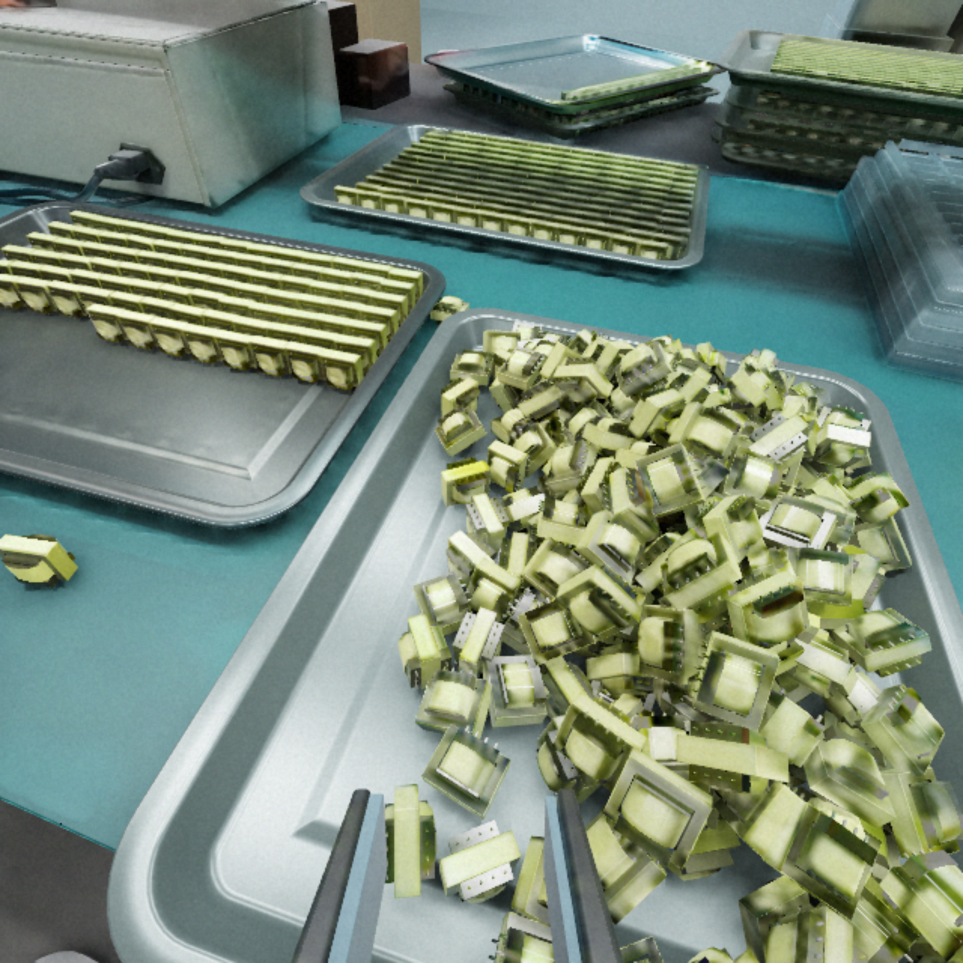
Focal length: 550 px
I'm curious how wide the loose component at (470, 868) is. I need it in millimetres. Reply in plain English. Roughly 26 millimeters.
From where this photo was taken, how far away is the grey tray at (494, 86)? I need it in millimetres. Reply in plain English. It's about 775 millimeters away.
